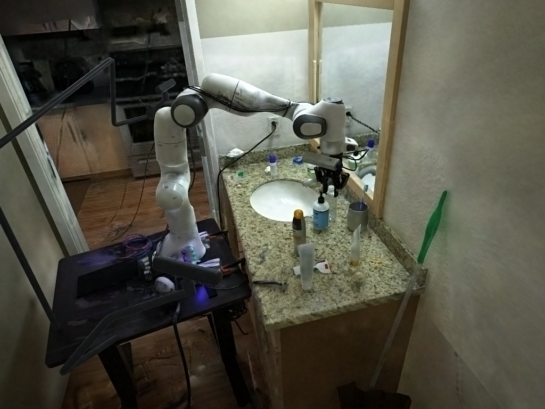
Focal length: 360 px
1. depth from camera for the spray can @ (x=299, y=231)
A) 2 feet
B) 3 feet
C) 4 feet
C
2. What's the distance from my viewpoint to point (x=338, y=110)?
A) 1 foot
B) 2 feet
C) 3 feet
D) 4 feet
D
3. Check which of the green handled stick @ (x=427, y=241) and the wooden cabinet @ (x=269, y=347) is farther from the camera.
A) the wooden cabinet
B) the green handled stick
A
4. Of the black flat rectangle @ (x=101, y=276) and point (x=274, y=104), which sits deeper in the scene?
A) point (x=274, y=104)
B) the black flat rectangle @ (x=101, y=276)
B
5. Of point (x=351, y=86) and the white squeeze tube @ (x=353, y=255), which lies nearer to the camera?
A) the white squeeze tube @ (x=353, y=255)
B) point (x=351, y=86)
A
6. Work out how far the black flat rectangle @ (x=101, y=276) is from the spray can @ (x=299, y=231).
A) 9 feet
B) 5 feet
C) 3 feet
C
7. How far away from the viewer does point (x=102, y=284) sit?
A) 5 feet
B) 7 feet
A
